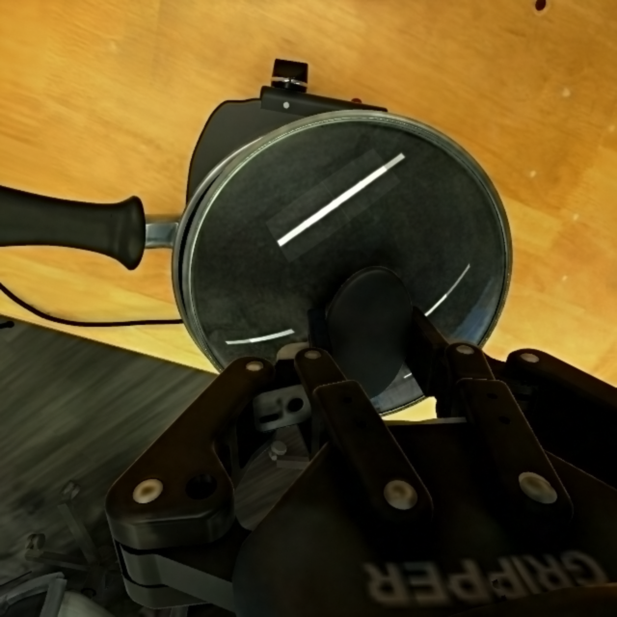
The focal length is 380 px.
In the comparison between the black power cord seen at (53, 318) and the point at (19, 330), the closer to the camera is the black power cord seen at (53, 318).
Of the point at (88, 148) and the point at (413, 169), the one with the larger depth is the point at (88, 148).
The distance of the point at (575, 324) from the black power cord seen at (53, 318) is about 59.1cm.
